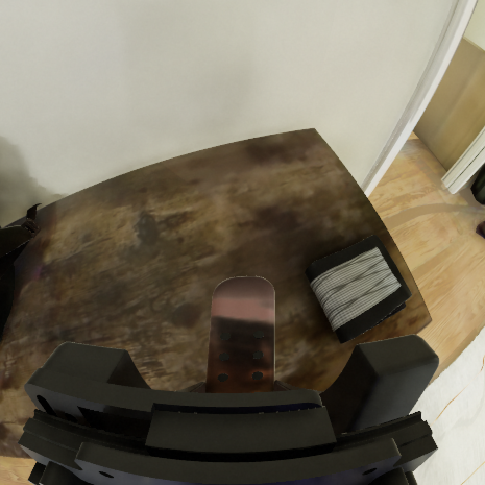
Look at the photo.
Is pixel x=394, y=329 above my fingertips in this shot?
yes
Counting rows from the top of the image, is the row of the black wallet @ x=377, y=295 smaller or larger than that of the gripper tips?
smaller
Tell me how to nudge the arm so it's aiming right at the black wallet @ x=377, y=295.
145mm to the right and 11mm up
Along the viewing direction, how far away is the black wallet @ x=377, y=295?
226mm
